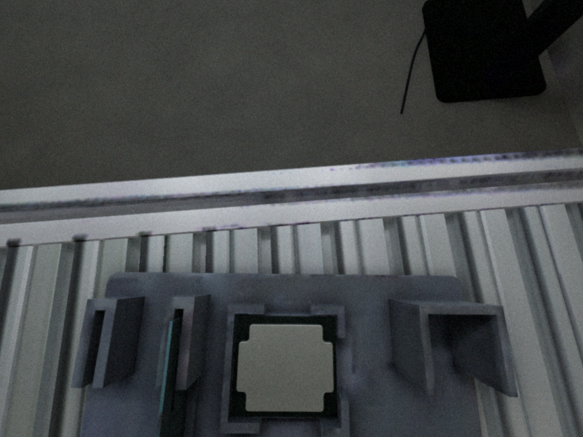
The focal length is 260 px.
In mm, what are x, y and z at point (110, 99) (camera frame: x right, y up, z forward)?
(-793, 524, 1149)

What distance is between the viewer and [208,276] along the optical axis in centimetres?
15.5

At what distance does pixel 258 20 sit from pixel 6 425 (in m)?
1.538

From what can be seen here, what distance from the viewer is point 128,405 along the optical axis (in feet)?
0.459

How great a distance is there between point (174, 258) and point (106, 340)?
5.3cm

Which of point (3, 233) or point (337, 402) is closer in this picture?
point (337, 402)

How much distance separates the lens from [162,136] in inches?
43.43

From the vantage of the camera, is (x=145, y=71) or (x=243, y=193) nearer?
(x=243, y=193)

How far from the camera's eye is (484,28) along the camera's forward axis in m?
1.194

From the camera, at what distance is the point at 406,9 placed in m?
1.255

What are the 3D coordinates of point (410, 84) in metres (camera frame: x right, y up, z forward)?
(0.543, 0.605, 1.153)

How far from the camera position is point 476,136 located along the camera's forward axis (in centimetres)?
108.9

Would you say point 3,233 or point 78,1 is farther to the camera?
point 78,1

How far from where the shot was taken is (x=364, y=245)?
0.164 m

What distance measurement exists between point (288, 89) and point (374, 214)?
1.141 m

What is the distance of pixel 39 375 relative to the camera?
0.490ft

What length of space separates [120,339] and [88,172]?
1219mm
